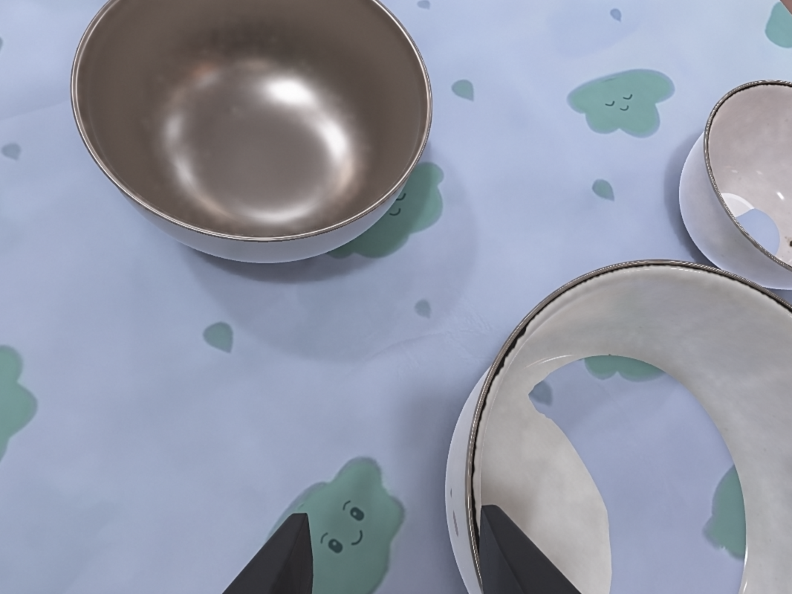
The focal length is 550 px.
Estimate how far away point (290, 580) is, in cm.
8.3
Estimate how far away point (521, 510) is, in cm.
22.7
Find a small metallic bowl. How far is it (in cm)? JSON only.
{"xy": [254, 123], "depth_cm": 25.8}
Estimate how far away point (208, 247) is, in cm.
19.5
